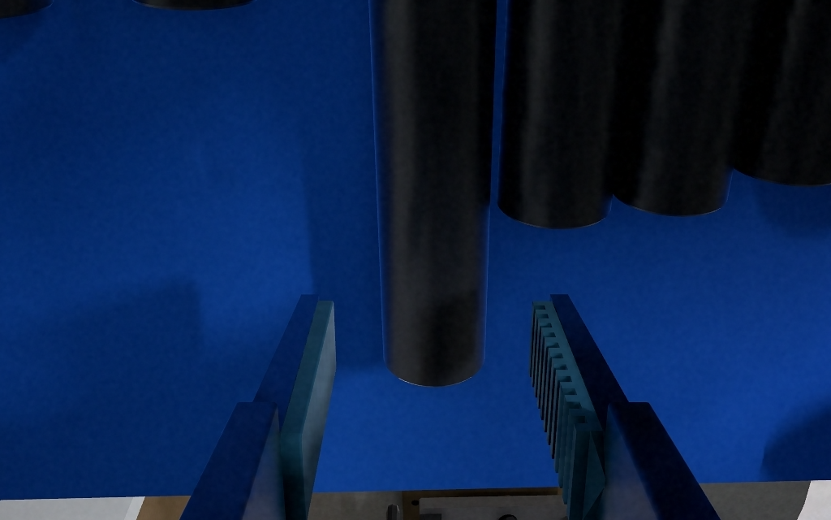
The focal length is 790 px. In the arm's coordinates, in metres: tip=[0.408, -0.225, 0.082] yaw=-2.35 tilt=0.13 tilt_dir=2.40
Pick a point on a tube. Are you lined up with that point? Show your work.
Tube: at (424, 279)
Going straight down, the gripper lands at: (432, 300)
Offset right in the image ≈ -0.002 m
Offset up in the image ≈ 0.005 m
Image right, in the arm's axes = (cos(yaw), sin(yaw)) = (cos(-2.35), sin(-2.35)) = (-0.703, -0.711)
Image up, in the arm's axes = (-sin(yaw), cos(yaw)) = (0.711, -0.703)
Move = offset right * image right + offset up * image up = -0.002 * (-0.703, -0.711) + 0.005 * (0.711, -0.703) = (0.005, -0.002) m
Goal = tip + move = (0.408, -0.225) + (0.005, -0.002) = (0.413, -0.227) m
Distance to move = sqrt(0.005^2 + (-0.002)^2) = 0.005 m
Lined up (within 0.02 m)? 0.005 < 0.02, so yes
